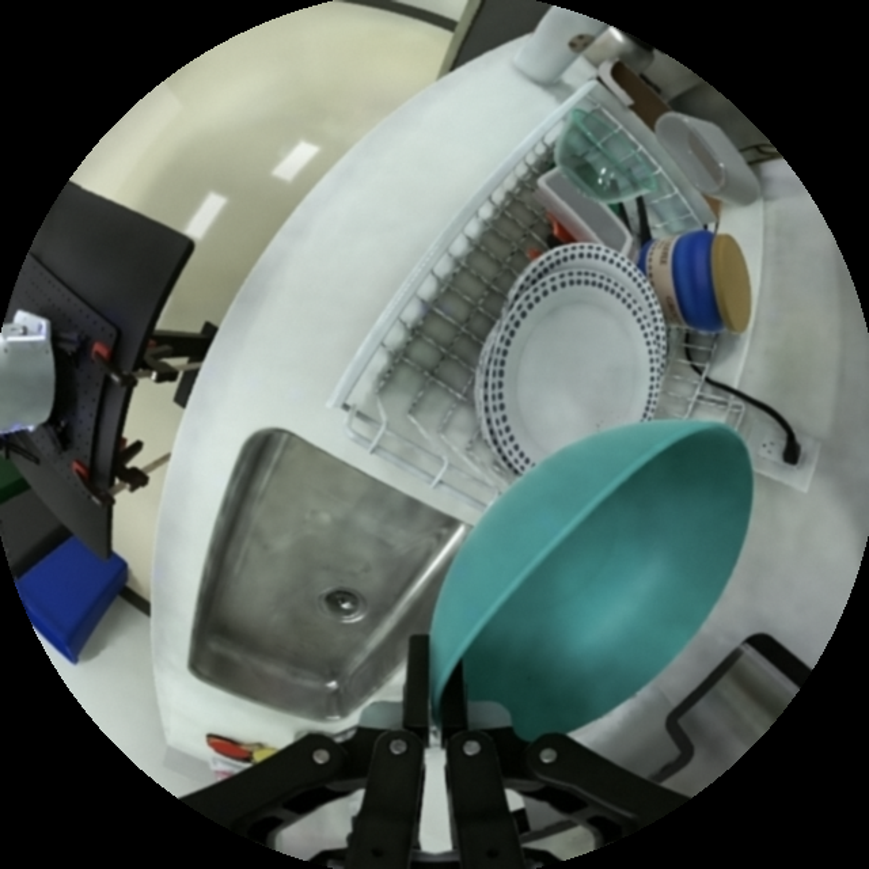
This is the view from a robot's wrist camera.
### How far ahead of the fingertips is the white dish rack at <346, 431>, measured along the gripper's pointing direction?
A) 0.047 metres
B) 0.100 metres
B)

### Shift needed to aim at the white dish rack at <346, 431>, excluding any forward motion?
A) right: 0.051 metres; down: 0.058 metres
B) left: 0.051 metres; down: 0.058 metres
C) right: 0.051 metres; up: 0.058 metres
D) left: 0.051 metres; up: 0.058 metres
D)

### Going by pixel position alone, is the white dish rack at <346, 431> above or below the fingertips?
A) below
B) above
B)

